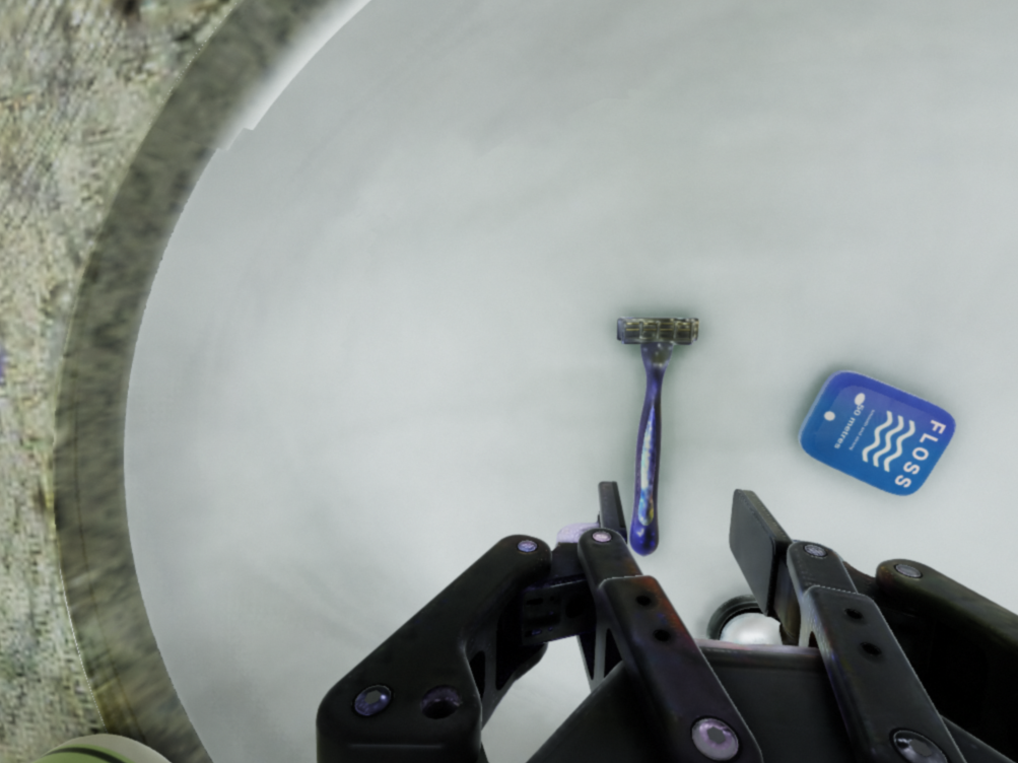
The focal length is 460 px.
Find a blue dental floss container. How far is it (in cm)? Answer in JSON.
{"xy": [891, 422], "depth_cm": 20.1}
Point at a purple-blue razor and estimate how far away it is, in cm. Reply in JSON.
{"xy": [660, 351], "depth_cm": 21.9}
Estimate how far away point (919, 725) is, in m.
0.063
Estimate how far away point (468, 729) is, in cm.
6.6
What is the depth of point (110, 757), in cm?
12.1
